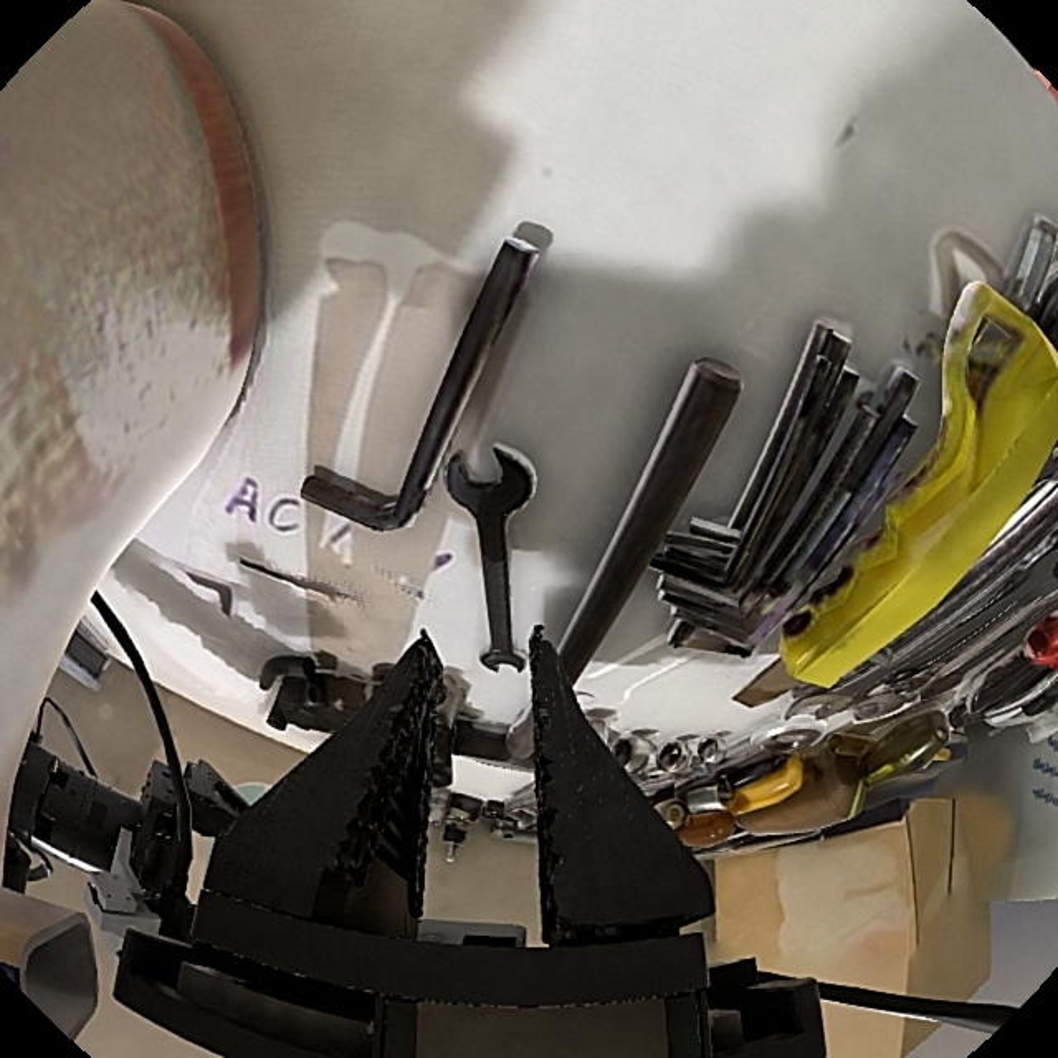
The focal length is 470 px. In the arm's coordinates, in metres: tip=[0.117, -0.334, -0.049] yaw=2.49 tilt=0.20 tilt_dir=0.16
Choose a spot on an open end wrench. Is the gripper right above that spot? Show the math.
Open end wrench: pixel (516, 491)
Going straight down, the gripper lands at: (506, 560)
Gap right in the image: about 0.004 m
Gap up in the image: about 0.029 m
Image right, in the arm's axes = (cos(yaw), sin(yaw)) = (cos(2.49), sin(2.49)) = (-0.795, 0.606)
Image up, in the arm's axes = (-sin(yaw), cos(yaw)) = (-0.606, -0.795)
Move = gap right * image right + gap up * image up = 0.004 * (-0.795, 0.606) + 0.029 * (-0.606, -0.795) = (-0.021, -0.021) m
Target = tip + move = (0.117, -0.334) + (-0.021, -0.021) = (0.096, -0.355) m
Length of the move = sqrt((-0.021)^2 + (-0.021)^2) = 0.030 m
Lined up (within 0.02 m)? 0.030 >= 0.02, so no
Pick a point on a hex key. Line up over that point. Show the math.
Hex key: pixel (772, 566)
Going straight down, the gripper lands at: (506, 560)
Gap right in the image: about 0.075 m
Gap up in the image: about 0.021 m
Image right, in the arm's axes = (cos(yaw), sin(yaw)) = (cos(2.49), sin(2.49)) = (-0.795, 0.606)
Image up, in the arm's axes = (-sin(yaw), cos(yaw)) = (-0.606, -0.795)
Move = gap right * image right + gap up * image up = 0.075 * (-0.795, 0.606) + 0.021 * (-0.606, -0.795) = (-0.072, 0.029) m
Target = tip + move = (0.117, -0.334) + (-0.072, 0.029) = (0.045, -0.305) m
Length of the move = sqrt((-0.072)^2 + 0.029^2) = 0.078 m
Lined up to begin with (within 0.02 m)? 0.078 >= 0.02, so no
